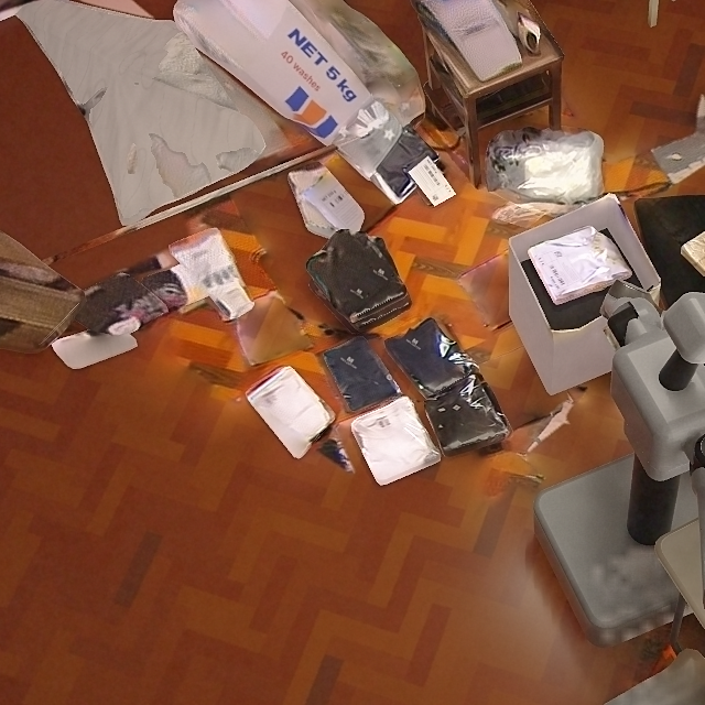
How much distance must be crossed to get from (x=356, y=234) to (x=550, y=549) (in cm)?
138.7

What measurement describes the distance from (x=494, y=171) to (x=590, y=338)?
0.940m

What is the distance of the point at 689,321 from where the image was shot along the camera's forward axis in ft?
10.016

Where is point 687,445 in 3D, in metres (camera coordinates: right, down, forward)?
(0.799, 0.222, 3.300)

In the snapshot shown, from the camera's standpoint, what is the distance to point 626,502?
4183mm

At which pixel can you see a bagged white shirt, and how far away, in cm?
(308,418), 472.7 cm

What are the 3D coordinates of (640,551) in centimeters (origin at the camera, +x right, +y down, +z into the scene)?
(85.3, 58.9, 410.2)

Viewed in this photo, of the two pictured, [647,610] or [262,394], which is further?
[262,394]

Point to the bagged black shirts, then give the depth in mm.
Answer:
(376, 281), 4817 mm

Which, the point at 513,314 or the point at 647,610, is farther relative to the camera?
the point at 513,314

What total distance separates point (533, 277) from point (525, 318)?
153 millimetres

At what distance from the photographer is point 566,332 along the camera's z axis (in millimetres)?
4248

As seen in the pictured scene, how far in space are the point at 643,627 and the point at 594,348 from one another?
0.905 meters

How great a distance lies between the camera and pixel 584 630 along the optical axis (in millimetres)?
4171

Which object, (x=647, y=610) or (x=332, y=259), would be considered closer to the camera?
(x=647, y=610)

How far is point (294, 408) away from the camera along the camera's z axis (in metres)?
4.750

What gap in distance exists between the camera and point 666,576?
4054mm

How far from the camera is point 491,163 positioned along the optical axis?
5055 millimetres

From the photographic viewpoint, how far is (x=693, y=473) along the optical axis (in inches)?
128.57

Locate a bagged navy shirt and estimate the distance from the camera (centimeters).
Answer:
(357,372), 478.7 centimeters
